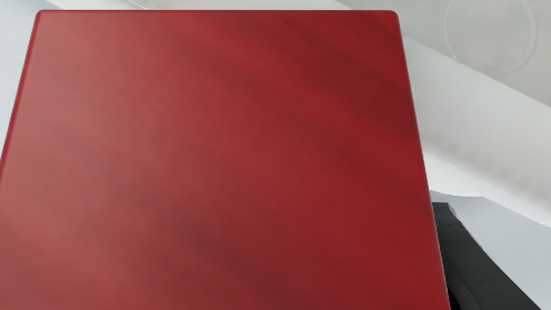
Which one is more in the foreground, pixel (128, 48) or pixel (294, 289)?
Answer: pixel (294, 289)
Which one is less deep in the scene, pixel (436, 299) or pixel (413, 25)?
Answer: pixel (436, 299)
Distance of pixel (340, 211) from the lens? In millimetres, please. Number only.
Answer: 88
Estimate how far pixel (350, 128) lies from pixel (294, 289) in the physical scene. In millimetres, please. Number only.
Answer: 23
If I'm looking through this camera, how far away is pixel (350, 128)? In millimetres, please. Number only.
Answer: 96
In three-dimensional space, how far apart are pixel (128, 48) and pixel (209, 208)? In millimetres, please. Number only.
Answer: 28
